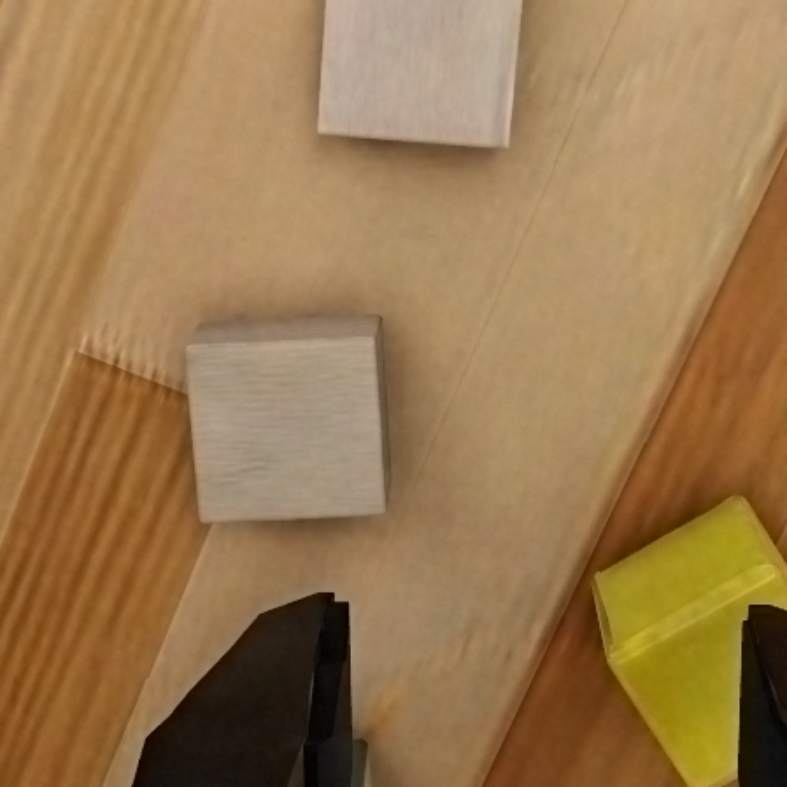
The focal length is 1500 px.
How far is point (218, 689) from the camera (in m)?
0.17
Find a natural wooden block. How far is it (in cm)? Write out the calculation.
Location: (325, 411)
Endpoints: (283, 319), (293, 520)
Apparent size = √((293 − 283)² + (520 − 319)²) = 201 px
Actual size ≈ 3.2 cm
Distance from the camera = focal length × actual size ÷ apparent size = 1500 × 3.2 ÷ 201 = 23.9 cm
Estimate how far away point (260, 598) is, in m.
0.26
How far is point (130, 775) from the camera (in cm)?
26.5
